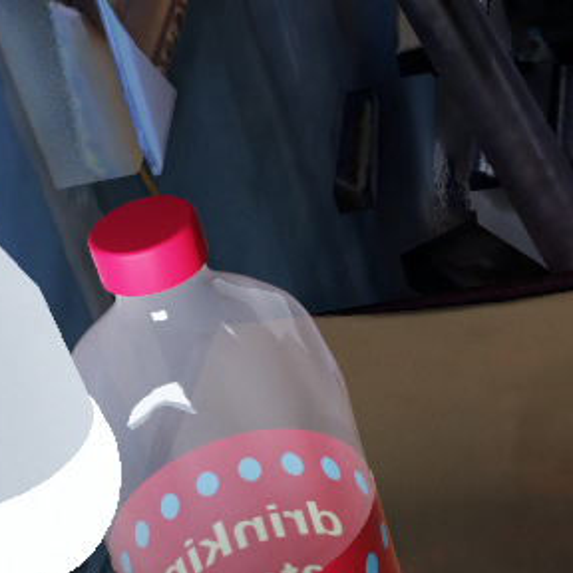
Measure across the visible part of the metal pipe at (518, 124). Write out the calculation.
True span ≈ 4.0 cm
Edges: (479, 147), (541, 112)
Span in pixels = √((541 − 479)² + (147 − 112)²) = 71 px
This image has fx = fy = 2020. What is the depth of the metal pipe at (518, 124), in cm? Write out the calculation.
Distance from the camera = focal length × true span / span in pixels = 2020 × 4.0 / 71 = 113.8 cm
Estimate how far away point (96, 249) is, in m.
0.53
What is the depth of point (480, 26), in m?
1.13
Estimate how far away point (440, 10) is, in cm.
112.2
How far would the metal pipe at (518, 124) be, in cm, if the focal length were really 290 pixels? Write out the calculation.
Distance from the camera = focal length × true span / span in pixels = 290 × 4.0 / 71 = 16.3 cm
